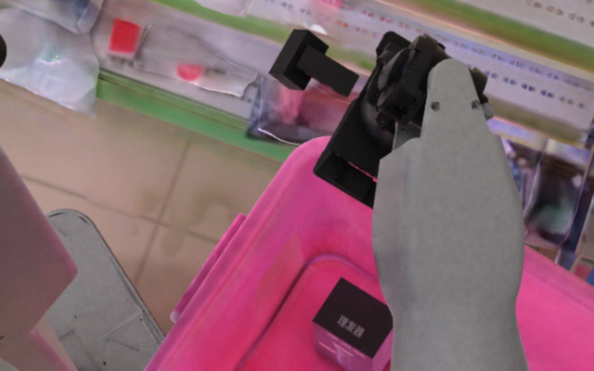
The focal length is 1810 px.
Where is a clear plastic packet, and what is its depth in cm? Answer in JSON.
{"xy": [179, 54], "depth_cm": 259.5}
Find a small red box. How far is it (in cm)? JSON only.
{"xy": [117, 43], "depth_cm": 259.3}
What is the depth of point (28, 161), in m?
2.747
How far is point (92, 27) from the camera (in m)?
2.625
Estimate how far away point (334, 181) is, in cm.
145.2
